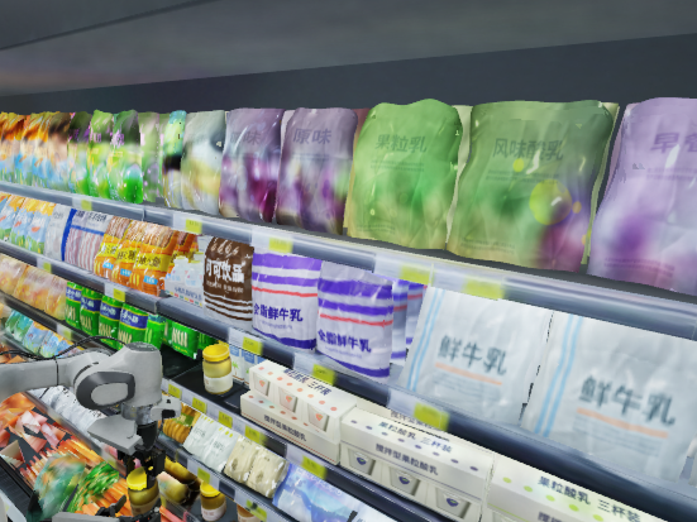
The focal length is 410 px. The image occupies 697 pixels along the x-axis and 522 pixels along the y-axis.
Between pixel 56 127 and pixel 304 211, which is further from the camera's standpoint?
pixel 56 127

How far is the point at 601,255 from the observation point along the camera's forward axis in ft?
1.69

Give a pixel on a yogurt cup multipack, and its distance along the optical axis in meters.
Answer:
[358,430], 0.757 meters

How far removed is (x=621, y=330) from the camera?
505mm

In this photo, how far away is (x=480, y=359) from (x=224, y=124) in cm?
66.9

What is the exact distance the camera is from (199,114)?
899 millimetres

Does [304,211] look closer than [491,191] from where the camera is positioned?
No

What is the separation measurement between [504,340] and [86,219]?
4.197ft

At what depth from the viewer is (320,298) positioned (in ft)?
2.35

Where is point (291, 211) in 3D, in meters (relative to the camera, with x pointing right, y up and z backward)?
(-0.106, 0.090, -0.762)

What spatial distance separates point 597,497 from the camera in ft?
2.05

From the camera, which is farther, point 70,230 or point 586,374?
point 70,230

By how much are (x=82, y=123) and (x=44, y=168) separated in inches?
9.46

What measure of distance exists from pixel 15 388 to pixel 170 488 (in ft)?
1.93

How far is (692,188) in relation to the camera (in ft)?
1.50

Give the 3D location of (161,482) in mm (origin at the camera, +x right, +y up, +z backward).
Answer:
(-580, -685, -1238)

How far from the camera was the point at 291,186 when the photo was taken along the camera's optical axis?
2.450 feet

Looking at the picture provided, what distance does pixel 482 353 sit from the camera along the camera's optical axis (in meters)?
0.58

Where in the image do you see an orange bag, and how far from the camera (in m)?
(160, 239), 1.046 m
